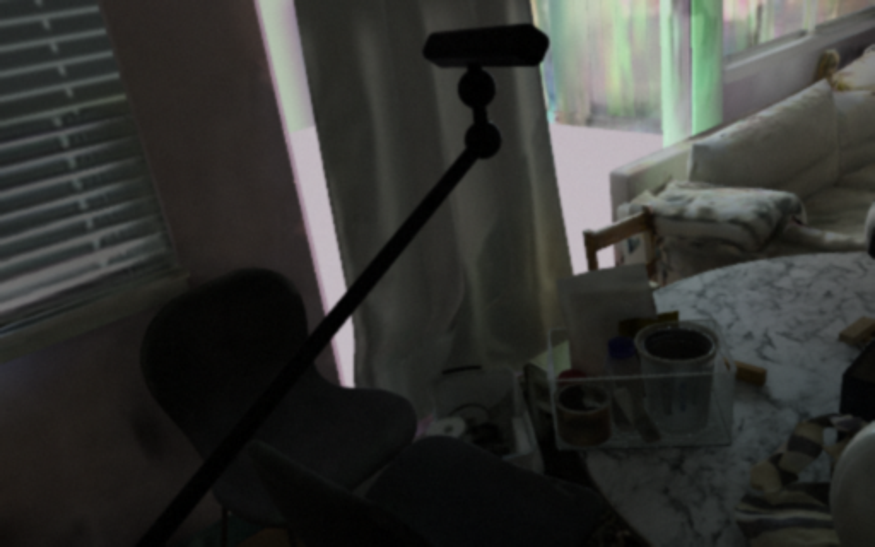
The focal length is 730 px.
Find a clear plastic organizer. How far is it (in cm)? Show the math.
Position in the image: (588, 407)
Endpoints: (550, 392), (734, 381)
Apparent size = sqrt((734 - 550)^2 + (392 - 381)^2) = 184 px
Real size ≈ 24.6 cm
Depth = focal length * real size / apparent size = 730 * 24.6 / 184 = 97.6 cm
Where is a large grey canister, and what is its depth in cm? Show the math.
Position in the image: (670, 366)
Endpoints: (637, 349), (719, 345)
Apparent size = sqrt((719 - 637)^2 + (349 - 345)^2) = 82 px
Real size ≈ 11.2 cm
Depth = focal length * real size / apparent size = 730 * 11.2 / 82 = 99.7 cm
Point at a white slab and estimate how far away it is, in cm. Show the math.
Position in the image: (605, 294)
Endpoints: (565, 330), (657, 311)
Apparent size = sqrt((657 - 565)^2 + (330 - 311)^2) = 94 px
Real size ≈ 14.0 cm
Depth = focal length * real size / apparent size = 730 * 14.0 / 94 = 108.7 cm
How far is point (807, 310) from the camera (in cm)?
133.8
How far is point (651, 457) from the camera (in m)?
1.032
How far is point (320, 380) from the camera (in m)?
1.902
